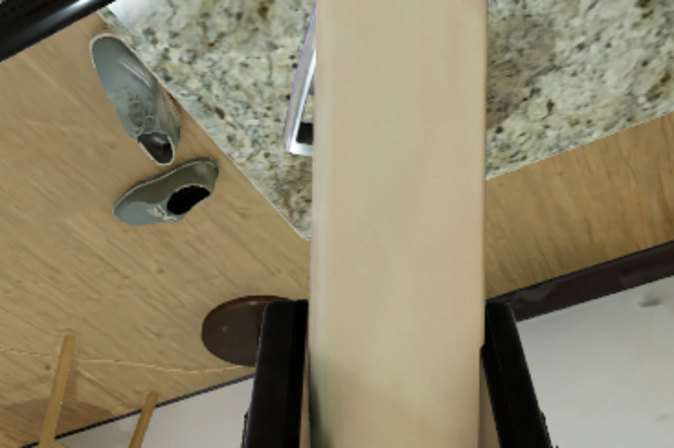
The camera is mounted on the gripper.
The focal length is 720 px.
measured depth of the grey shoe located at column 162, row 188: 1.67 meters
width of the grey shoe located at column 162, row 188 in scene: 0.12 meters
